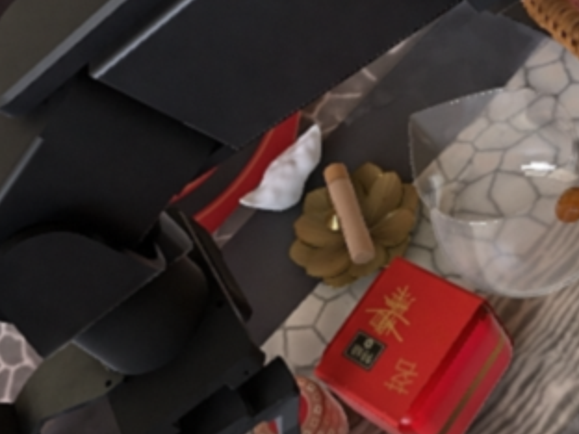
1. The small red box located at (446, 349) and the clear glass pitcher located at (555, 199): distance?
9.1 cm
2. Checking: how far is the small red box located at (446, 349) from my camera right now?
It's 43.1 cm away.
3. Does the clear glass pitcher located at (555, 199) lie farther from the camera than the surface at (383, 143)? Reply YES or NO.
NO
